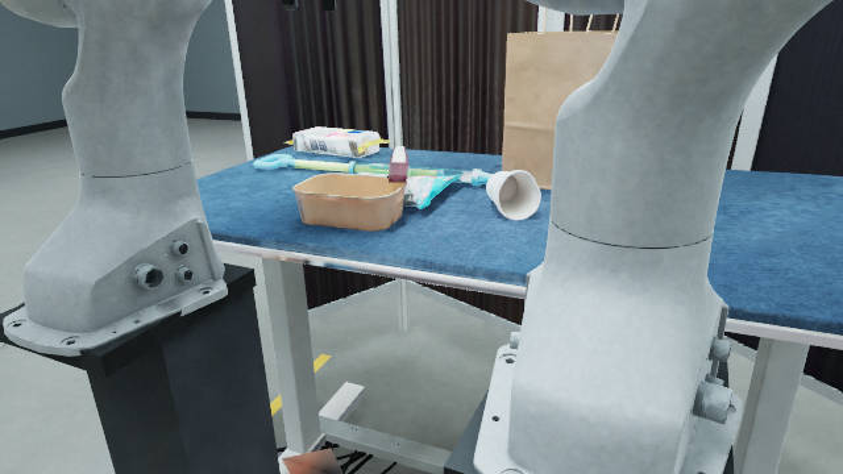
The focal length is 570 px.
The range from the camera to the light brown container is 0.952 m.
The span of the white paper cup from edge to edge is 0.071 m.
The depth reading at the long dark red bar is 0.906 m.
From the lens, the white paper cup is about 0.936 m away.
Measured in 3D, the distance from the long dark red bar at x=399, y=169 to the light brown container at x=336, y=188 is 0.121 m.
